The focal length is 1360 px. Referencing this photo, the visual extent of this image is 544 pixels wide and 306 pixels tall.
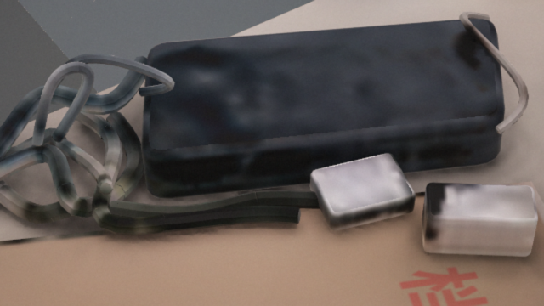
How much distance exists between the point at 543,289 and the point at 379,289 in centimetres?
8.8

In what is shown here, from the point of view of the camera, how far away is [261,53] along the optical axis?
32.71 inches

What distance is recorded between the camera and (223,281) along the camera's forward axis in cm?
73.4

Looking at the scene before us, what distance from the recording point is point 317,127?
0.78m

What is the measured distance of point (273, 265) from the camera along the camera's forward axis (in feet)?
2.44

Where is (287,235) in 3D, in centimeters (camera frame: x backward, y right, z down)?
(-75.8, 0.9, 4.6)

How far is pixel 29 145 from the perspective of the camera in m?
0.82

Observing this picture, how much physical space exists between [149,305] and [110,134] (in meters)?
0.13

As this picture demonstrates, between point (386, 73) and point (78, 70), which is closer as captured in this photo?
point (78, 70)

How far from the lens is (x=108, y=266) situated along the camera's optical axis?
740 mm

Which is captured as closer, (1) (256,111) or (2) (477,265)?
(2) (477,265)

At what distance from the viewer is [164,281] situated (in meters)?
0.73

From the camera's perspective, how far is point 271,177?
2.592ft

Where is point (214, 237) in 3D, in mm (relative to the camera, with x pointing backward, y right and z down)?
(-756, -32, 47)

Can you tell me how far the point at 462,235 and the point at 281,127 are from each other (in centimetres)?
12.3

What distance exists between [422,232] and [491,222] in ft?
0.16

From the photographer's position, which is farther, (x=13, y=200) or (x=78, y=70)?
(x=13, y=200)
